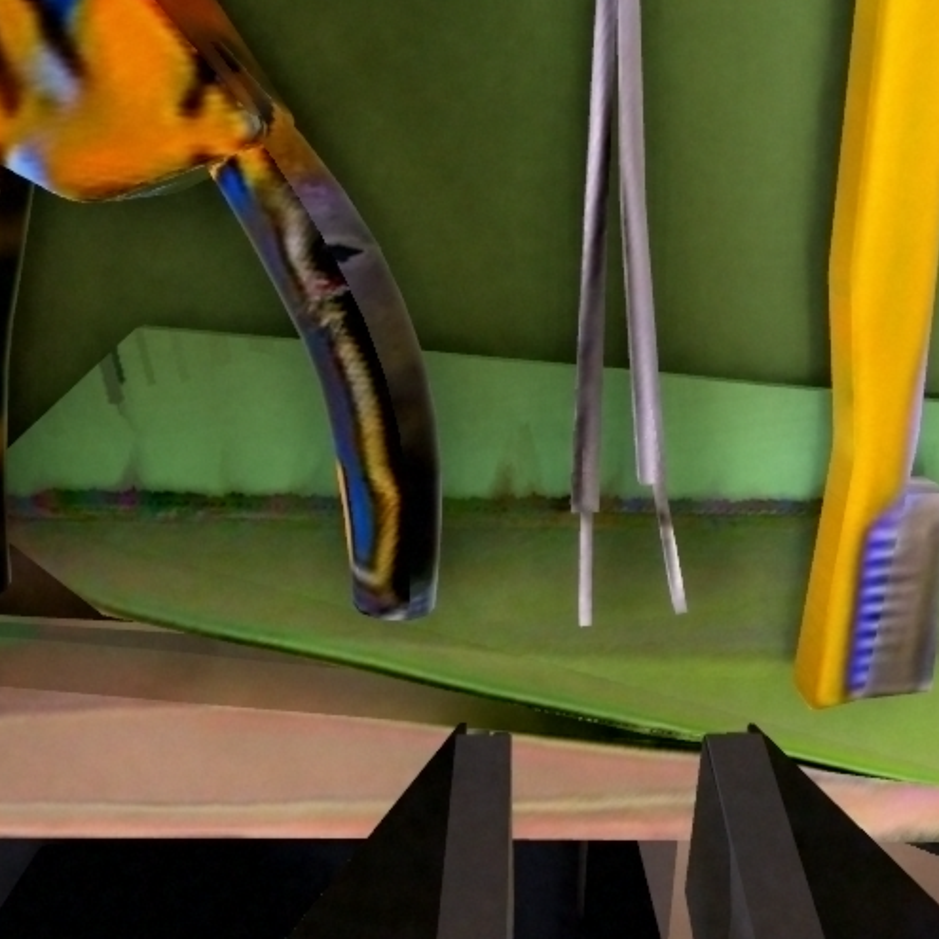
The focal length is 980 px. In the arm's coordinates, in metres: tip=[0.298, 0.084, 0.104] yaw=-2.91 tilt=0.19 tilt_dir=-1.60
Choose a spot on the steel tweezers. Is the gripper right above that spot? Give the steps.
Steel tweezers: pixel (587, 473)
Spot straight below the gripper: (569, 645)
Offset right in the picture ≈ 0.002 m
Offset up in the picture ≈ 0.030 m
Picture right, in the arm's axes = (cos(yaw), sin(yaw)) = (cos(-2.91), sin(-2.91)) = (-0.973, -0.230)
Picture up, in the arm's axes = (-sin(yaw), cos(yaw)) = (0.230, -0.973)
Move = offset right * picture right + offset up * picture up = 0.002 * (-0.973, -0.230) + 0.030 * (0.230, -0.973) = (0.005, -0.030) m
Goal = tip + move = (0.298, 0.084) + (0.005, -0.030) = (0.303, 0.054) m
Distance to move = sqrt(0.005^2 + (-0.030)^2) = 0.030 m
Lined up (within 0.02 m)? 0.030 >= 0.02, so no
